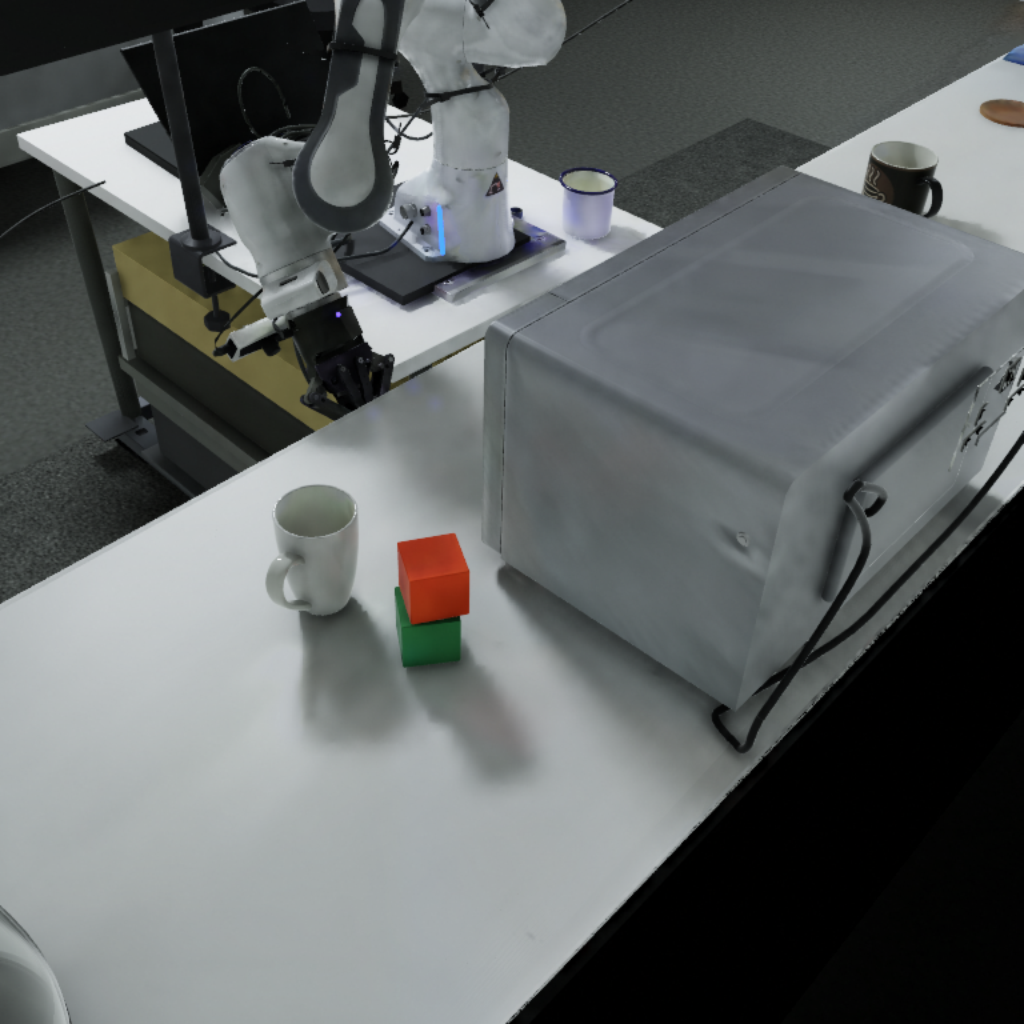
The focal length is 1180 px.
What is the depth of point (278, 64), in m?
1.959
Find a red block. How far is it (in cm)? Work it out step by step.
Pixel: (423, 591)
Endpoints: (427, 537), (441, 619)
Apparent size = √((441 - 427)² + (619 - 537)²) = 83 px
True size ≈ 6.8 cm
Distance = focal length × true size / apparent size = 1180 × 6.8 / 83 = 96.7 cm
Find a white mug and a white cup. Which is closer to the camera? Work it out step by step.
White mug: at (591, 222), depth ≈ 187.0 cm
White cup: at (307, 564), depth ≈ 97.7 cm
Depths: 97.7 < 187.0
Answer: white cup
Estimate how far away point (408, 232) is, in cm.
182.1
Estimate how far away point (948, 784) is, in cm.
184.3
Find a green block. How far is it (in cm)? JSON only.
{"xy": [428, 636], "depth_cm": 97.2}
